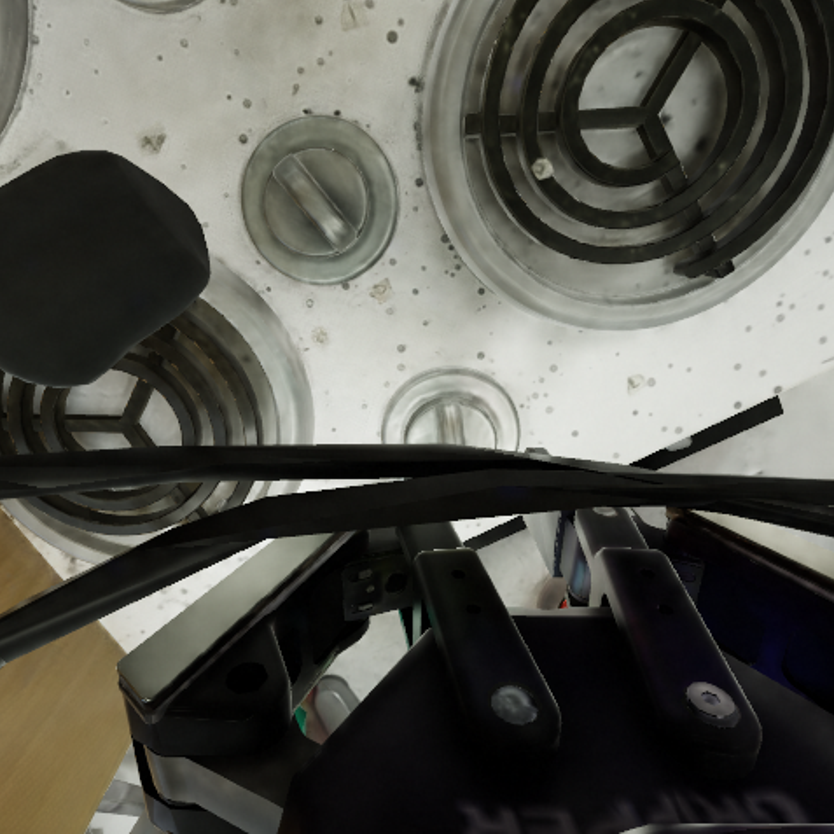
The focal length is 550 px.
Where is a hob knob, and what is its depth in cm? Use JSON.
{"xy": [298, 193], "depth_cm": 16.8}
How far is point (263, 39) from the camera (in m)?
0.172
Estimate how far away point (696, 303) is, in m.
0.183
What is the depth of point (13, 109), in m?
0.180
